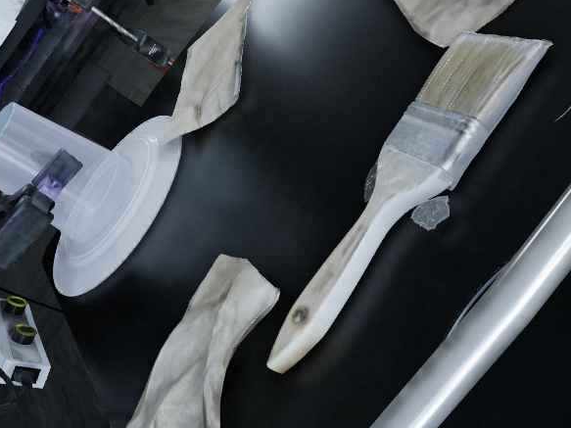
<question>If you measured straight from the white plate at (78, 268) to the paint brush at (477, 73) with a ruler, what would you get? A rough figure will do.</question>
<answer>16 inches</answer>
<question>Which is the far one, the paint brush at (477, 73) or the white plate at (78, 268)?</question>
<answer>the white plate</answer>
<question>What's the distance between the clear plastic cup at (7, 166) and pixel (321, 98)? A rough figure will do.</question>
<answer>11 inches</answer>
<question>Between pixel (193, 427) and the clear plastic cup at (7, 166), which is nearer the lens?</question>
<answer>pixel (193, 427)</answer>
<question>What's the z-distance of pixel (451, 376) from the camera? A rough figure will do.</question>
<answer>7 inches</answer>
<question>Which one is closer to the lens, pixel (55, 79) or pixel (362, 158), in this image?</question>
<answer>pixel (362, 158)</answer>
<question>Pixel (559, 262) to pixel (193, 427), how far? A rough figure will do.</question>
<answer>10 inches</answer>
<question>Can you see whether pixel (321, 98) or pixel (559, 262) is farther from the camera?</question>
<answer>pixel (321, 98)</answer>
